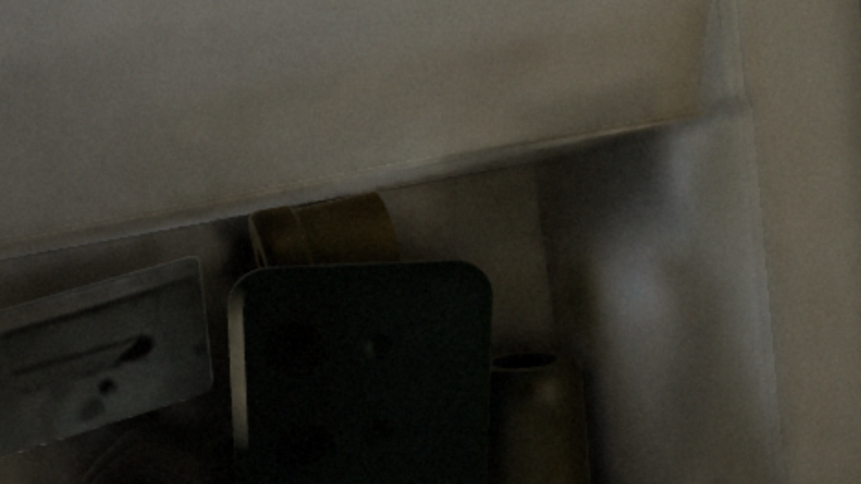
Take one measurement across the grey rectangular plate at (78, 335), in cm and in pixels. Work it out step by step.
Real size ≈ 4.7 cm
Edges: (61, 292), (99, 426)
Apparent size = √((99 − 61)² + (426 − 292)²) = 139 px
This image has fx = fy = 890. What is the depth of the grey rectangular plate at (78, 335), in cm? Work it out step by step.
Distance from the camera = focal length × real size / apparent size = 890 × 4.7 / 139 = 30.1 cm
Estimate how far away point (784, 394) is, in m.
0.197
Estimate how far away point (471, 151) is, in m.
0.192
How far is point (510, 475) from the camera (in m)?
0.305
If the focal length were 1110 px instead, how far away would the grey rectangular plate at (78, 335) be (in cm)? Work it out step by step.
Distance from the camera = focal length × real size / apparent size = 1110 × 4.7 / 139 = 37.5 cm
